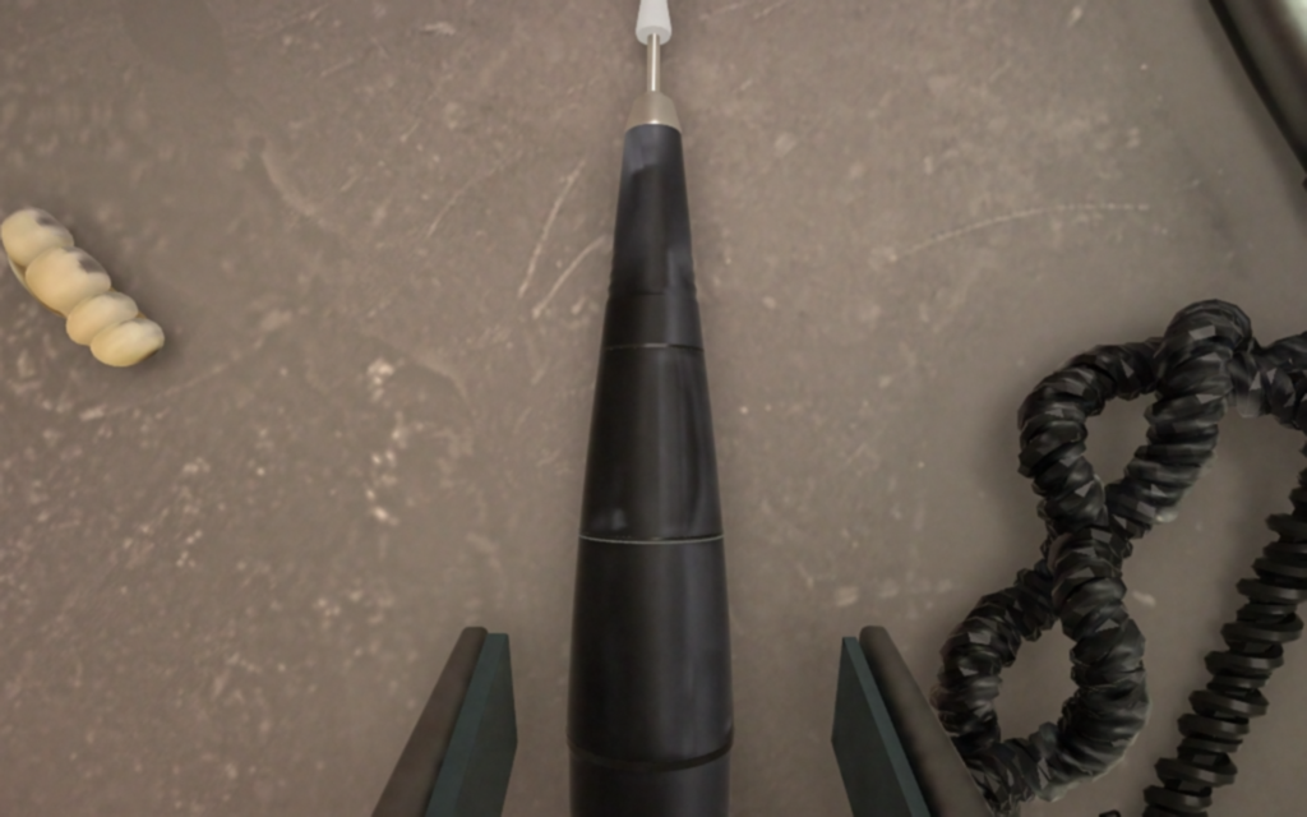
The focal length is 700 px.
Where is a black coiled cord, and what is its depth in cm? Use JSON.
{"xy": [1279, 589], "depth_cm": 12.6}
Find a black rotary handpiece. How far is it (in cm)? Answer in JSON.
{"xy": [656, 719], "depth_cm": 10.8}
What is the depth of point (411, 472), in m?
0.14
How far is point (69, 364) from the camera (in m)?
0.14
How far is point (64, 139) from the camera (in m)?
0.14
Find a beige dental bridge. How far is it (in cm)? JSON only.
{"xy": [59, 272], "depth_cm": 12.6}
